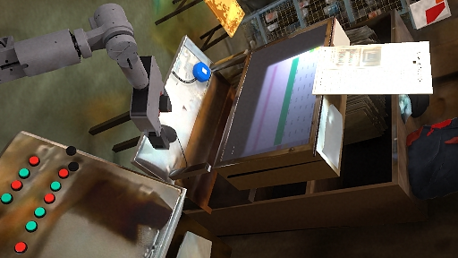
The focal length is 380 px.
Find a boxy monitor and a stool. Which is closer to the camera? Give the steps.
Boxy monitor: at (275, 143), depth ≈ 107.7 cm
Stool: at (227, 15), depth ≈ 269.7 cm
Comparison: 107.7 < 269.7
Closer to the camera: boxy monitor
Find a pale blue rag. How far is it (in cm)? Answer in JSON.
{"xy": [403, 100], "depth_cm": 194.1}
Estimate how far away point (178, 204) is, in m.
1.039
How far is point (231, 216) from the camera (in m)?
2.331
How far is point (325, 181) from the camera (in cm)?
208.5
